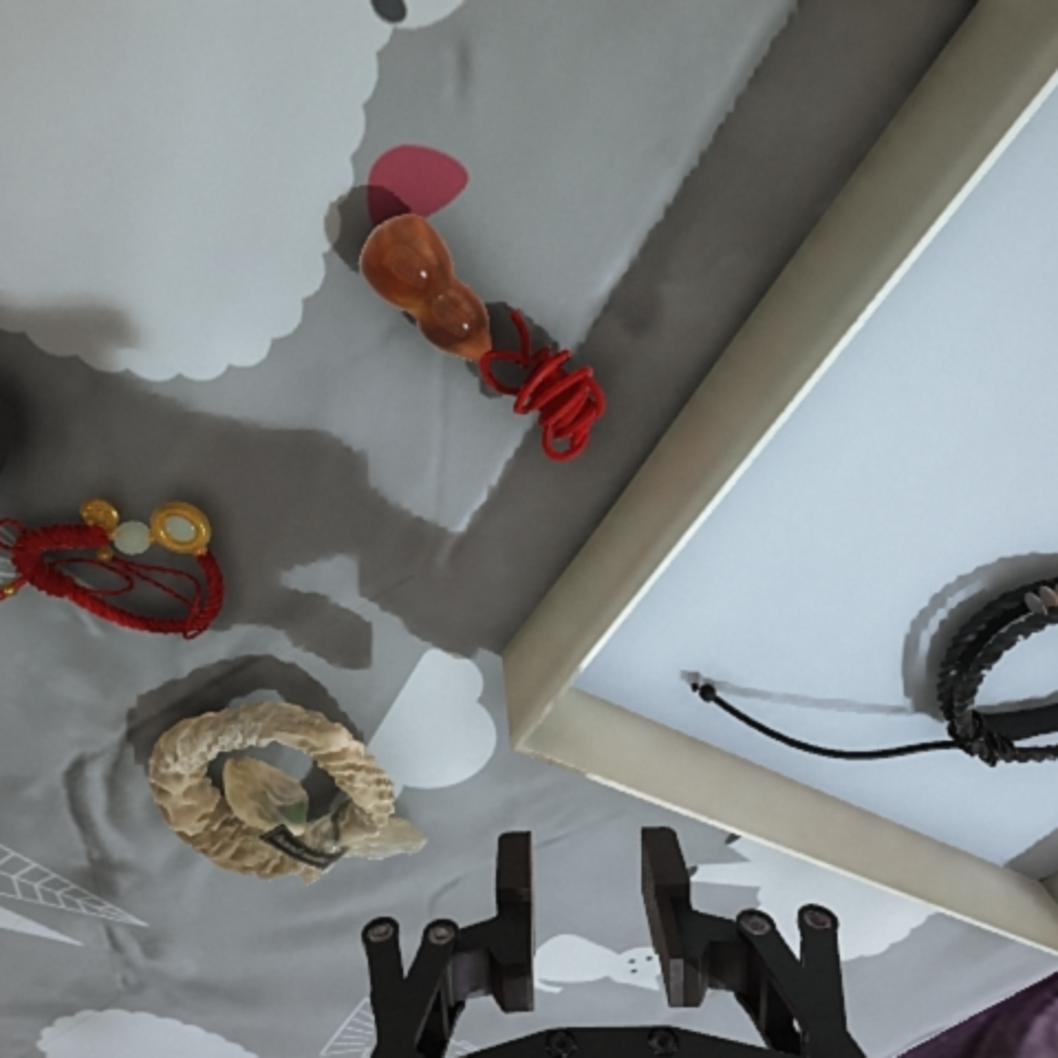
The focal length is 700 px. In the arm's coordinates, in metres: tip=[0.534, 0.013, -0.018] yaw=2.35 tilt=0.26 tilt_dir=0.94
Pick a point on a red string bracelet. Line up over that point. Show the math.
Red string bracelet: at (179, 536)
Going straight down, the gripper lands at: (561, 691)
Error right in the picture ≈ -0.096 m
Error up in the picture ≈ 0.067 m
Picture right, in the arm's axes = (cos(yaw), sin(yaw)) = (cos(2.35), sin(2.35)) = (-0.703, 0.711)
Picture up, in the arm's axes = (-sin(yaw), cos(yaw)) = (-0.711, -0.703)
Move = error right · picture right + error up · picture up = -0.096 · (-0.703, 0.711) + 0.067 · (-0.711, -0.703) = (0.020, -0.115) m
Goal = tip + move = (0.534, 0.013) + (0.020, -0.115) = (0.554, -0.102) m
Length of the move = √(0.020² + (-0.115)²) = 0.117 m
Already lined up (within 0.02 m)? 0.117 ≥ 0.02, so no
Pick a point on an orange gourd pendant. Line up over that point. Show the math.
Orange gourd pendant: at (549, 386)
Going straight down, the gripper lands at: (561, 691)
Error right in the picture ≈ -0.002 m
Error up in the picture ≈ 0.103 m
Picture right, in the arm's axes = (cos(yaw), sin(yaw)) = (cos(2.35), sin(2.35)) = (-0.703, 0.711)
Picture up, in the arm's axes = (-sin(yaw), cos(yaw)) = (-0.711, -0.703)
Move = error right · picture right + error up · picture up = -0.002 · (-0.703, 0.711) + 0.103 · (-0.711, -0.703) = (-0.072, -0.074) m
Goal = tip + move = (0.534, 0.013) + (-0.072, -0.074) = (0.462, -0.061) m
Length of the move = √((-0.072)² + (-0.074)²) = 0.103 m
Already lined up (within 0.02 m)? 0.103 ≥ 0.02, so no
